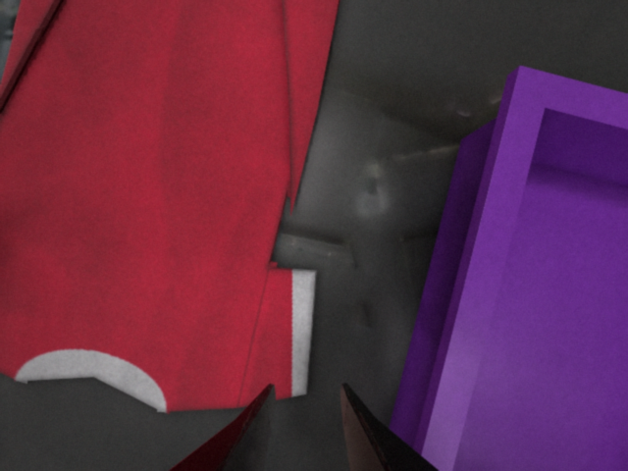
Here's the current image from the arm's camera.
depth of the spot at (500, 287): 17.8 cm
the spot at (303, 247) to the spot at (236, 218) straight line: 6.7 cm
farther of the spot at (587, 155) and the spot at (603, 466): The spot at (603, 466)
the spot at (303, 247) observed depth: 18.0 cm
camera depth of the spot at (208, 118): 17.3 cm
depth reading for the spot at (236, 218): 17.4 cm
